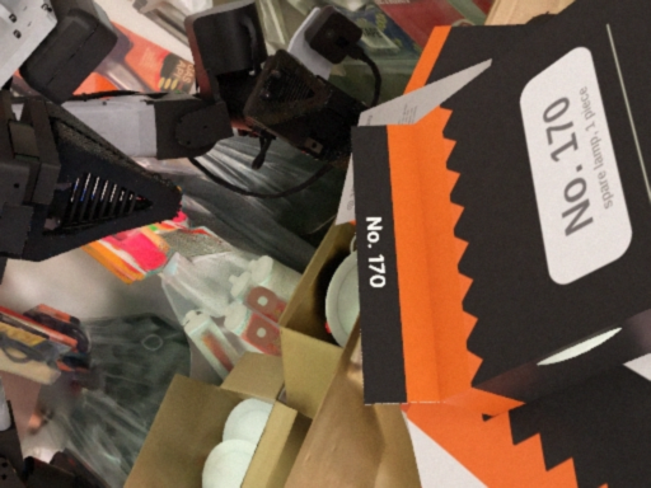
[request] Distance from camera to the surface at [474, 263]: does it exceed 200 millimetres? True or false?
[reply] true
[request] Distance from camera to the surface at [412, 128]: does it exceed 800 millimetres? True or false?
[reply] false
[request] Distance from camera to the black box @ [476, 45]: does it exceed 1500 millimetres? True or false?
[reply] false
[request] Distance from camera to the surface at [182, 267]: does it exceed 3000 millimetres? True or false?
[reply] false
